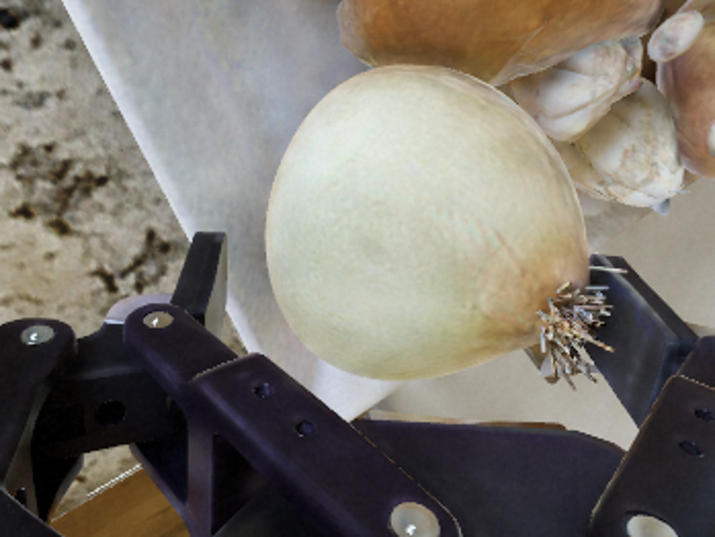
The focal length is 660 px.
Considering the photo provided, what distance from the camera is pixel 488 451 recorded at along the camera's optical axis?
0.10 metres

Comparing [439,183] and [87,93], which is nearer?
[439,183]

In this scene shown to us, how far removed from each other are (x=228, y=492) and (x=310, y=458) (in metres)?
0.03

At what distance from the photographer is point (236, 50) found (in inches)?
7.50

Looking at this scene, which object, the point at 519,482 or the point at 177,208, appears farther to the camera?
the point at 177,208

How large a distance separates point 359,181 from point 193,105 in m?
0.06

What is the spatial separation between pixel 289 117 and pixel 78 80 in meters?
0.07

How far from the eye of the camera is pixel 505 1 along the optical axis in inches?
6.55

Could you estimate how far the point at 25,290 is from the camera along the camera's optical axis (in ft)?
0.65

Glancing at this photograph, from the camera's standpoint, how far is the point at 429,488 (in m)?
0.09

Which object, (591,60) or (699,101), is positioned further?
(699,101)

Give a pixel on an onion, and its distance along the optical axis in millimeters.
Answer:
[414, 210], 145 millimeters

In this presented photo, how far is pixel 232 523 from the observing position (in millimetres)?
82

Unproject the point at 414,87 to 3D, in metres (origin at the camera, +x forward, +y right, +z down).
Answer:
(0.156, 0.014, -0.044)

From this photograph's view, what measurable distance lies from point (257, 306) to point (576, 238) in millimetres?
101

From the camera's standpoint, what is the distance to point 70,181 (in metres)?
0.19

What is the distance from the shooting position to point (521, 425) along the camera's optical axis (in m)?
0.10

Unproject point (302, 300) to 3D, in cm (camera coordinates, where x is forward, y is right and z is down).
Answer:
(16.6, -1.4, 0.7)
